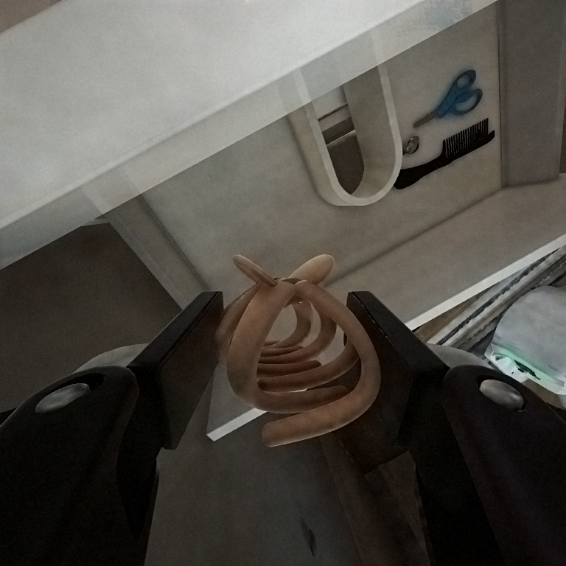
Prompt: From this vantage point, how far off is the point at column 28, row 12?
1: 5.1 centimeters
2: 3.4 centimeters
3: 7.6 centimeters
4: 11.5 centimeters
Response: 4

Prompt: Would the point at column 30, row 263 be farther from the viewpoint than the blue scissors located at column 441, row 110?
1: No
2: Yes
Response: 1

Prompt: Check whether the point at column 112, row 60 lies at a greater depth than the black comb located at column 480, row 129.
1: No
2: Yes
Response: 1

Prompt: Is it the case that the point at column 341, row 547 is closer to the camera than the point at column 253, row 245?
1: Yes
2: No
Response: 2

